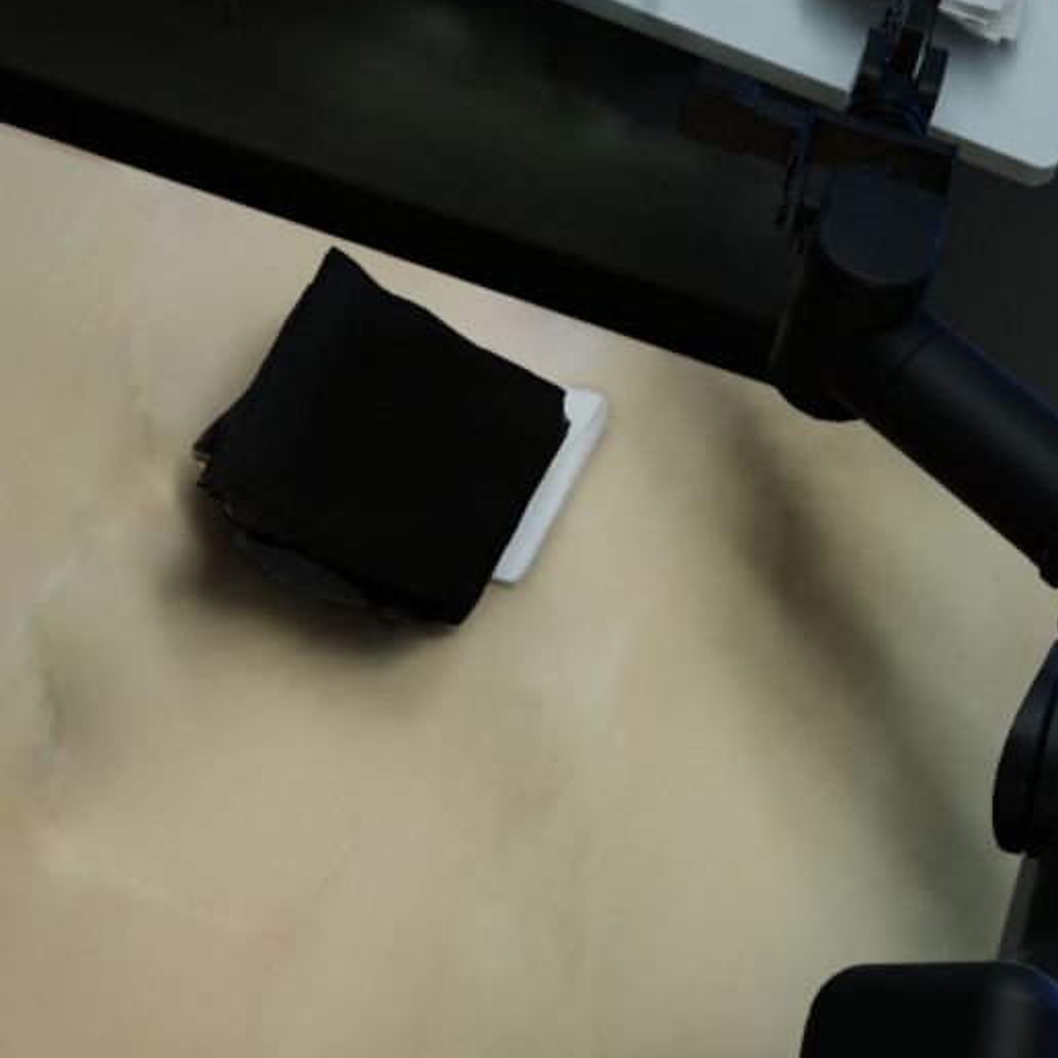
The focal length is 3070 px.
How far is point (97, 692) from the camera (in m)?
1.890
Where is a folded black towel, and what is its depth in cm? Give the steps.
Location: (329, 454)
Opposite edges: (266, 375), (510, 514)
Size in pixels = √((510 - 266)² + (514 - 375)²) = 281 px
Actual size ≈ 17.1 cm
Distance = focal length × actual size / size in pixels = 3070 × 17.1 / 281 = 186.8 cm
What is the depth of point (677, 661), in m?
1.945
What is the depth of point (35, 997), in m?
1.814
